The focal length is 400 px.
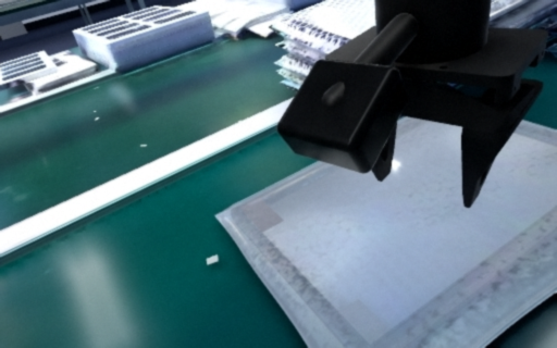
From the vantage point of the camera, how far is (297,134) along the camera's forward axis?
0.165m

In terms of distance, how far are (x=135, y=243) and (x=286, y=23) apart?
29.2 centimetres

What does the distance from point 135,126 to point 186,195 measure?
0.216m

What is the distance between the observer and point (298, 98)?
6.84 inches

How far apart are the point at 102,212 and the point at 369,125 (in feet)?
0.961

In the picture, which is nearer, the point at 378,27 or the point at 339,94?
the point at 339,94

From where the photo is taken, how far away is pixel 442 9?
0.606ft

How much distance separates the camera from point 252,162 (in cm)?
39.6

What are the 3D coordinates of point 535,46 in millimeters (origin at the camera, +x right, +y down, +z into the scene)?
(126, -62, 194)

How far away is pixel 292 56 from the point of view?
0.476m

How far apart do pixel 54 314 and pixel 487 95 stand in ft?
1.002

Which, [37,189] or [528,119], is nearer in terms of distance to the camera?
[528,119]

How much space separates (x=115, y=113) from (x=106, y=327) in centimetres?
41.0

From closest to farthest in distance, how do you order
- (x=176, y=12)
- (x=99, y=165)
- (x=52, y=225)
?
(x=52, y=225)
(x=99, y=165)
(x=176, y=12)

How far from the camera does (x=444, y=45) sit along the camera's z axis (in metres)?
0.194

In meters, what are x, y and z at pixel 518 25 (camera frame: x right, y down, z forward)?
(0.242, -0.150, 0.401)

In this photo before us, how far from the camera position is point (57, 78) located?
0.743m

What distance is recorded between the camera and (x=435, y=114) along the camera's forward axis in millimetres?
205

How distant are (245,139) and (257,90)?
0.162 meters

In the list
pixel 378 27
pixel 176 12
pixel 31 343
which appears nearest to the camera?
pixel 378 27

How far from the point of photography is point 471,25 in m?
0.191

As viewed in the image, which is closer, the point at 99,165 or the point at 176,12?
the point at 99,165

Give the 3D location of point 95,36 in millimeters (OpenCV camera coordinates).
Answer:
(-373, -280, 808)
